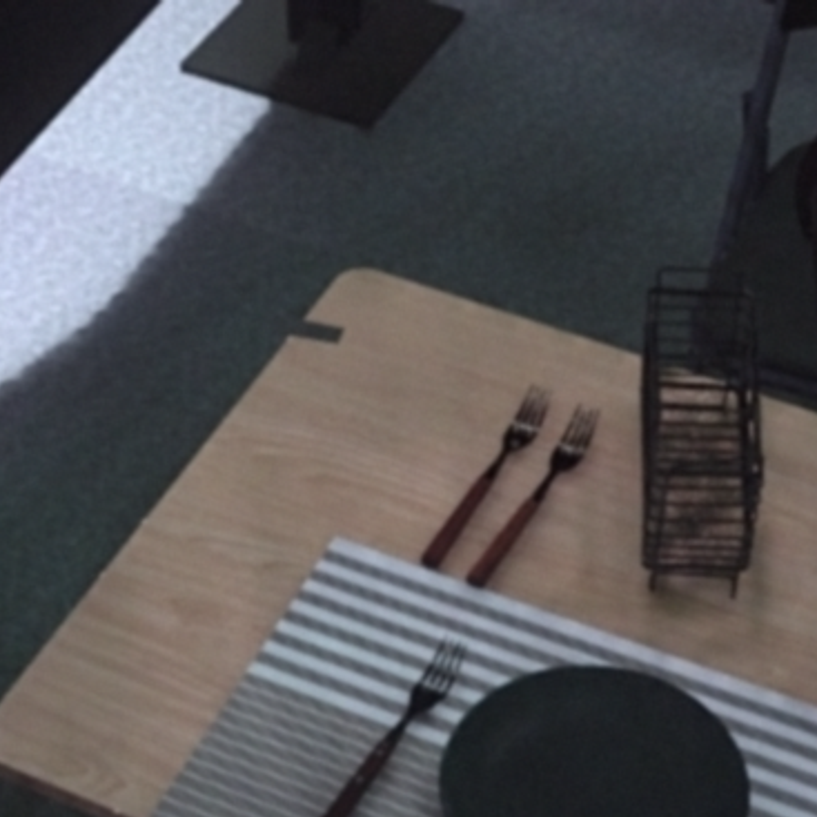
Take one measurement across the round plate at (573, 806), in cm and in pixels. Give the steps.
Real size ≈ 21.3 cm
Edge pixels: (439, 788), (750, 788)
Size in the image = 750 - 439 = 311 px
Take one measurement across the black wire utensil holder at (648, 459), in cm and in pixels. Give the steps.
Real size ≈ 9.0 cm
Edge pixels: (641, 433), (761, 432)
Size in the image = √((761 - 641)² + (433 - 432)²) = 120 px
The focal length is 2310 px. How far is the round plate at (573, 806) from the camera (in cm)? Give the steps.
Distance from the camera = focal length · real size / size in the image = 2310 · 21.3 / 311 = 158.2 cm
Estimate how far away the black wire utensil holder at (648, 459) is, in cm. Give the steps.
Distance from the camera = focal length · real size / size in the image = 2310 · 9.0 / 120 = 173.2 cm
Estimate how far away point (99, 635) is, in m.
1.714
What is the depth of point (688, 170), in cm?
309.4
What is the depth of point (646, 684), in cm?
164.6
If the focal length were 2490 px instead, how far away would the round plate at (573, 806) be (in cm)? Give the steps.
Distance from the camera = focal length · real size / size in the image = 2490 · 21.3 / 311 = 170.5 cm
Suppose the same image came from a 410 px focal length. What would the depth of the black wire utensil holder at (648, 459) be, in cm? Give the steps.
Distance from the camera = focal length · real size / size in the image = 410 · 9.0 / 120 = 30.8 cm
